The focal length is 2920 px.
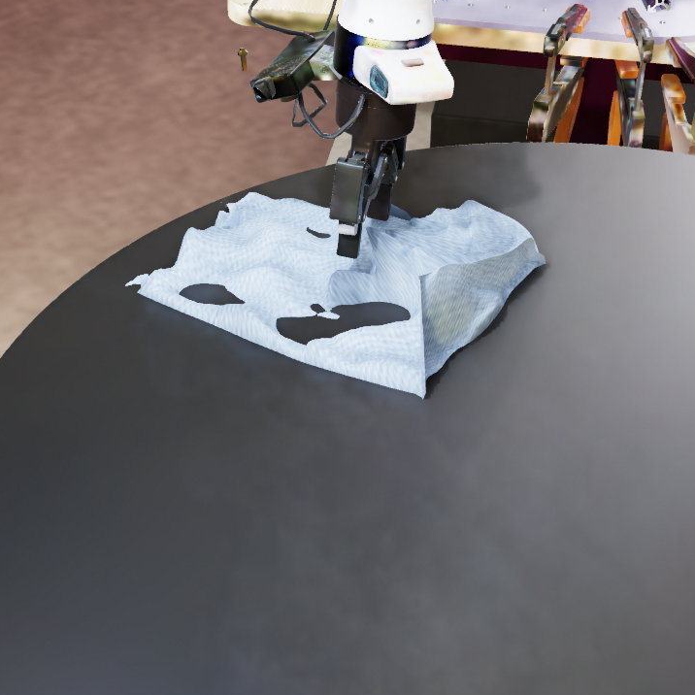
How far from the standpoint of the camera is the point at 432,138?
383.3cm

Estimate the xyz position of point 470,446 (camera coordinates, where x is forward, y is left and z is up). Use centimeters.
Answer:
(256.6, -10.8, -8.7)

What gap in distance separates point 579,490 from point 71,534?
0.438m

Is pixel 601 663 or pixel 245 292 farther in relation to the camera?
pixel 245 292

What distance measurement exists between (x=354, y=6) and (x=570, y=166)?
1.240 ft

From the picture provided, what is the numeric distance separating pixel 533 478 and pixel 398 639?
0.234 metres

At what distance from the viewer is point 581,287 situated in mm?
2748

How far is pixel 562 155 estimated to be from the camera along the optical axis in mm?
2923

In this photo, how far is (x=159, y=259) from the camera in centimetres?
278.7

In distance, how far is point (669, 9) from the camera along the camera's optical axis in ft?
10.081

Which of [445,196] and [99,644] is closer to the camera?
[99,644]

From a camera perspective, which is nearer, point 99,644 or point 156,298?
point 99,644

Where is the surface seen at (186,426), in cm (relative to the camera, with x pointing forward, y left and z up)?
(258.9, 14.2, -7.0)

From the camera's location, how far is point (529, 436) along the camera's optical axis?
257.6cm

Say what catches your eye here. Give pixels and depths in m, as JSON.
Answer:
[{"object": "blue cloth", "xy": [442, 290], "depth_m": 2.602}]

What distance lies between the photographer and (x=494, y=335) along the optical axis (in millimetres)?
2691

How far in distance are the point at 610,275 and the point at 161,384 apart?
0.447m

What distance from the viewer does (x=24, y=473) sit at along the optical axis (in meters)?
2.540
